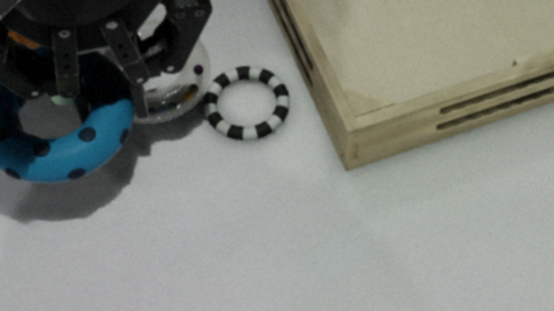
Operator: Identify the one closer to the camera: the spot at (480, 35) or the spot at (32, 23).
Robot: The spot at (32, 23) is in front.
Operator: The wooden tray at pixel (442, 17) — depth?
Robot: Its depth is about 72.4 cm.
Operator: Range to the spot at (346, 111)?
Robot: Its depth is about 62.4 cm.
